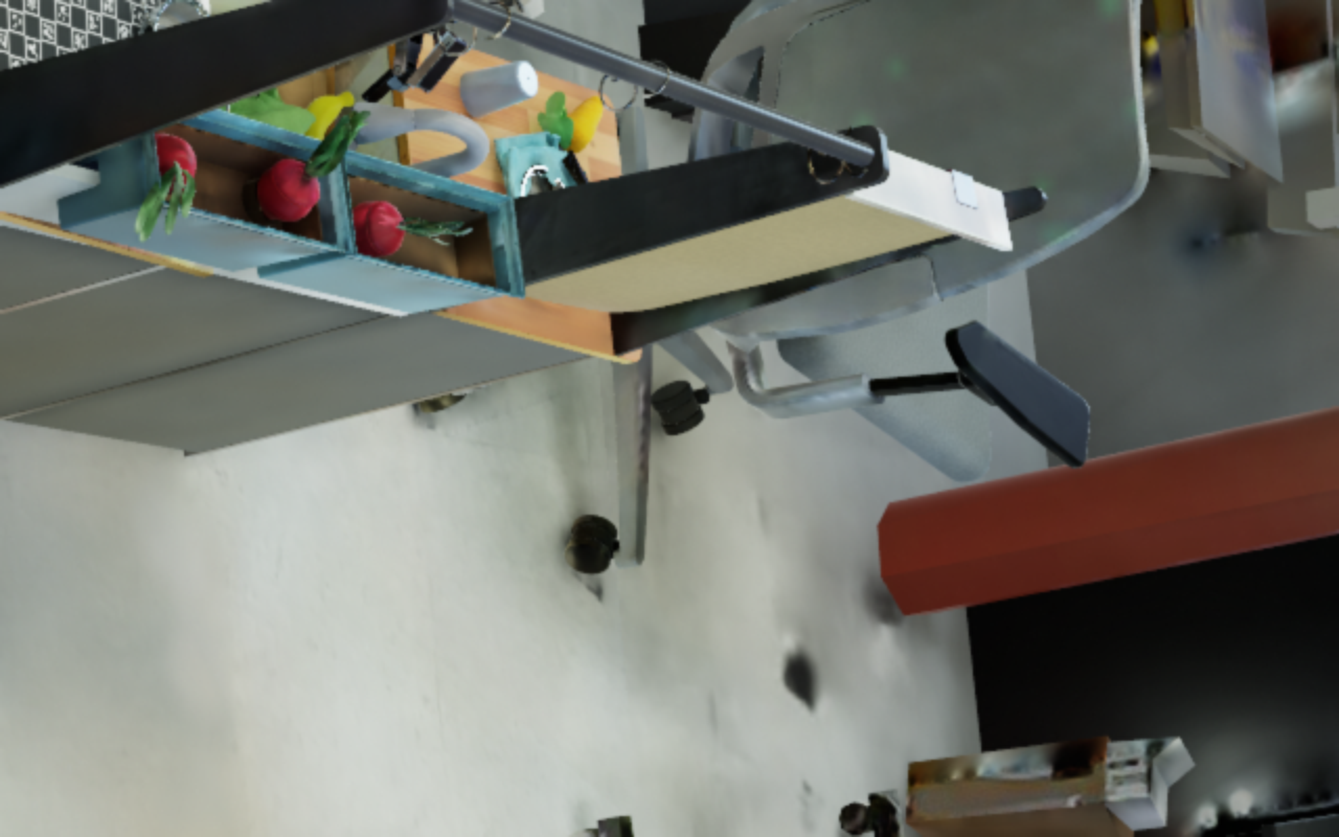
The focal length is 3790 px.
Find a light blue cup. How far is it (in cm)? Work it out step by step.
Pixel: (509, 80)
Opposite edges: (460, 97), (537, 82)
Apparent size = sqrt((537 - 460)**2 + (97 - 82)**2) = 78 px
True size ~ 7.9 cm
Distance = focal length * true size / apparent size = 3790 * 7.9 / 78 = 383.9 cm
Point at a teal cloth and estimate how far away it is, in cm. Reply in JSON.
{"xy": [542, 151], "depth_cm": 385.7}
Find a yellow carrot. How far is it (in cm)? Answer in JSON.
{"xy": [578, 120], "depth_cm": 390.8}
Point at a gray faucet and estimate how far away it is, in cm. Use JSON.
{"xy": [390, 120], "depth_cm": 336.8}
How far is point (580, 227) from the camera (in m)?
3.562
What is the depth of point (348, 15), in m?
2.872
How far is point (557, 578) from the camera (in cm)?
483.8
